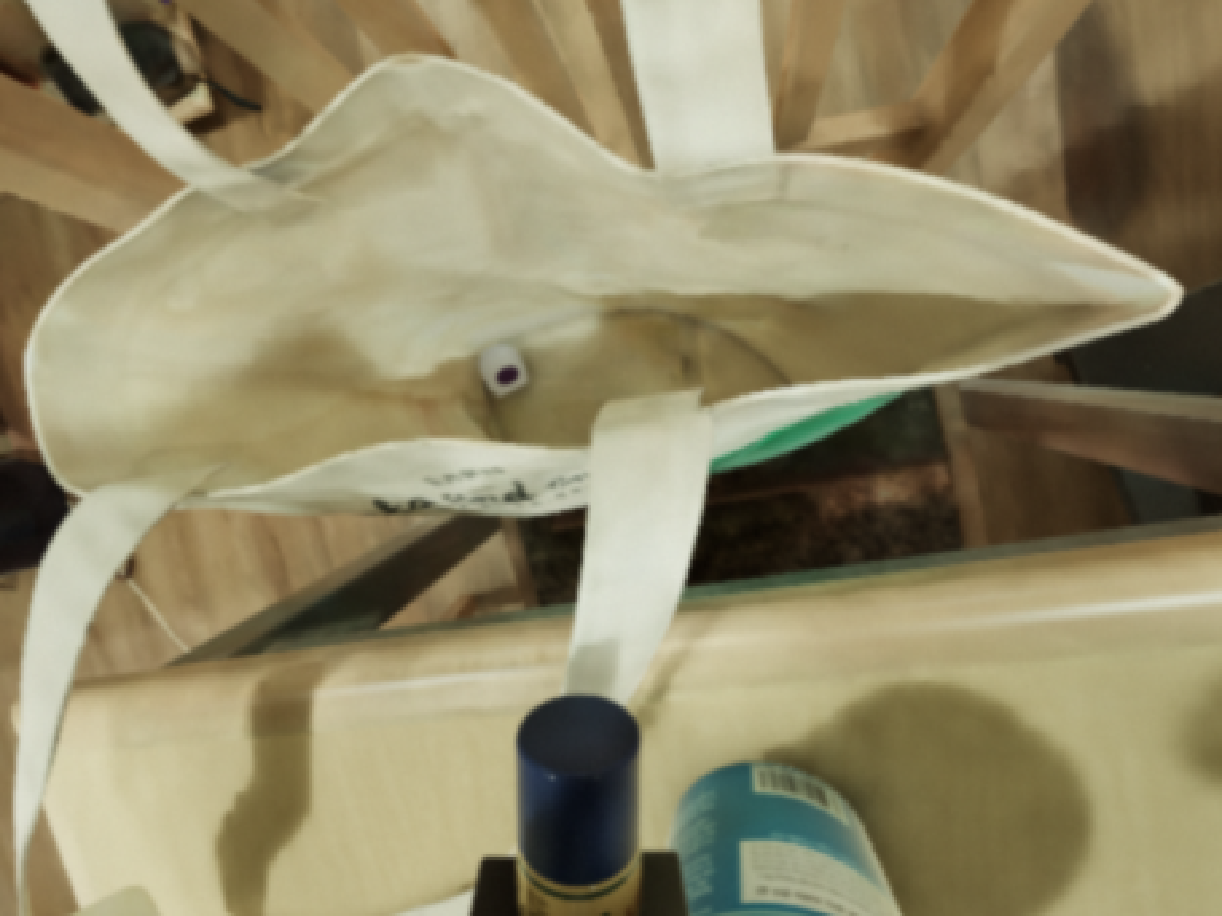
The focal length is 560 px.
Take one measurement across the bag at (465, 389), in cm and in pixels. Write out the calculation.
True size ≈ 35.0 cm
Edge pixels: (32, 422), (1074, 344)
Size in the image = √((1074 − 32)² + (422 − 344)²) = 1045 px
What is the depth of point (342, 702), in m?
0.245
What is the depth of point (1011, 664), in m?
0.187
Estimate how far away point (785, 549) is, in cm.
51.7
